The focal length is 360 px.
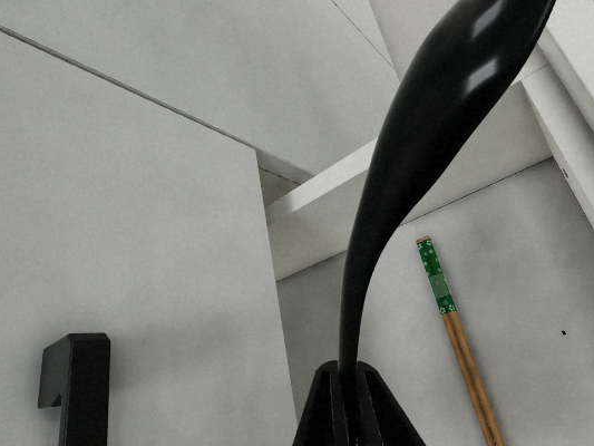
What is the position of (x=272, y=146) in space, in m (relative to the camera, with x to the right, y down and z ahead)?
(-0.018, -0.059, 0.283)

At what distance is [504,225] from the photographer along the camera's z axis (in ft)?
0.954

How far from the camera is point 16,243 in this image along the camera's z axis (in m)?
0.135

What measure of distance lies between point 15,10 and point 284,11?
0.306 metres

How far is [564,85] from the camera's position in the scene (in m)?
0.176

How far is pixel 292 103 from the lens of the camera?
338 millimetres

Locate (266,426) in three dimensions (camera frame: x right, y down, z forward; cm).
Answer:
(-1.4, 9.8, 17.8)

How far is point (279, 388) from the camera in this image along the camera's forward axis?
7.57 inches

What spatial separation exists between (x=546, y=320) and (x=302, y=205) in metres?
0.201

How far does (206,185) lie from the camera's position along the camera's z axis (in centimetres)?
21.4

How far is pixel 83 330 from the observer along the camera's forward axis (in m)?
0.138

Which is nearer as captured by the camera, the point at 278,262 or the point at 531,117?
the point at 531,117

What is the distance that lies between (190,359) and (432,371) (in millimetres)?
228

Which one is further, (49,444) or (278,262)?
(278,262)

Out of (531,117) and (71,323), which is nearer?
(71,323)

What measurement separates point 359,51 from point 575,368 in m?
0.525

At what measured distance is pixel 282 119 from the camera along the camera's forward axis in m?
0.311

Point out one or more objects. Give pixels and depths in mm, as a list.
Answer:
- black spoon (475,41): 73 mm
- wooden chopsticks (430,259): 320 mm
